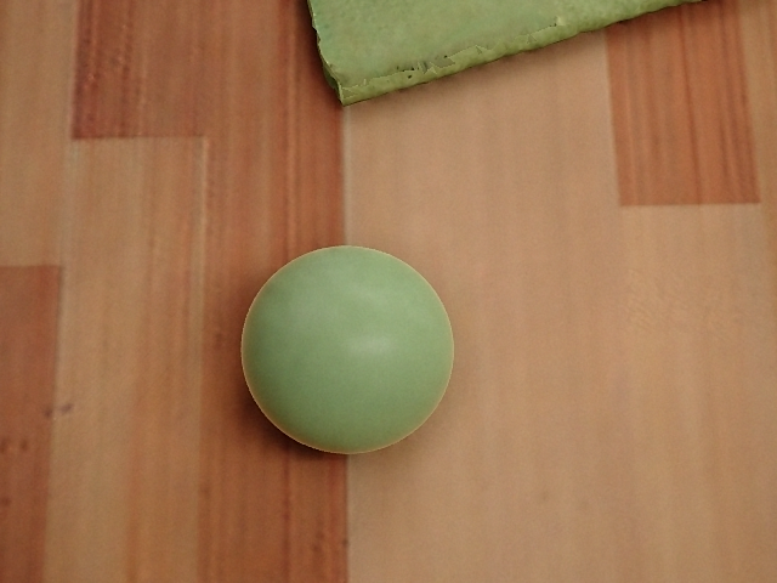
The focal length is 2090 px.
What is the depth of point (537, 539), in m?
0.416
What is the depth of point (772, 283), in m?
0.441
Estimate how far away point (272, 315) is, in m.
0.399
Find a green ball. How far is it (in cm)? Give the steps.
Position in the image: (313, 323)
Edges: (241, 349), (453, 349)
Size in pixels = 453 − 241 = 212 px
Physical size ≈ 4.1 cm
Distance = focal length × physical size / size in pixels = 2090 × 4.1 / 212 = 40.4 cm
